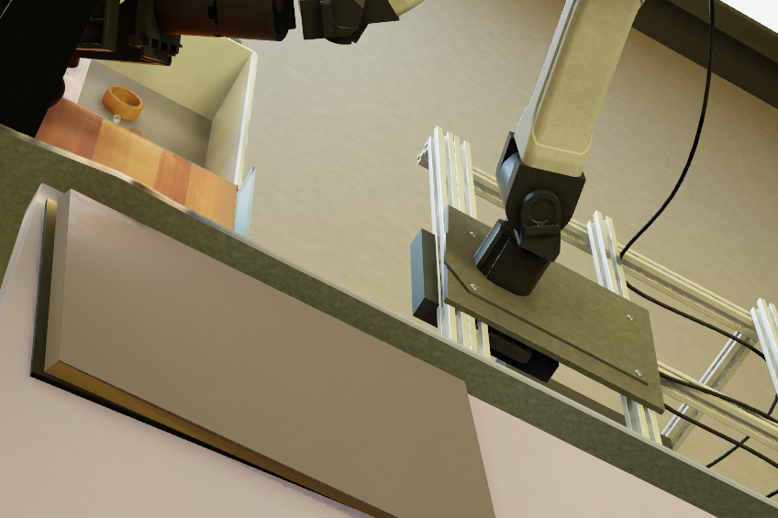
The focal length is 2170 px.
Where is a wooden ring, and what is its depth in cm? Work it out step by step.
Position in the image: (127, 108)
Endpoints: (104, 93), (140, 111)
Size in pixels = √((140 − 104)² + (111 − 93)²) = 40 px
True size ≈ 4.1 cm
Depth = focal length × true size / size in pixels = 2170 × 4.1 / 40 = 222.4 cm
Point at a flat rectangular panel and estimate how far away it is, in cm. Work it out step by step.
Position in the image: (345, 394)
Endpoints: (38, 277), (483, 463)
Size in pixels = √((483 − 38)² + (463 − 277)²) = 482 px
True size ≈ 31.0 cm
Depth = focal length × true size / size in pixels = 2170 × 31.0 / 482 = 139.6 cm
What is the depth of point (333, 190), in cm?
355.0
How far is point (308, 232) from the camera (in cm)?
336.5
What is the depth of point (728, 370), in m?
2.37
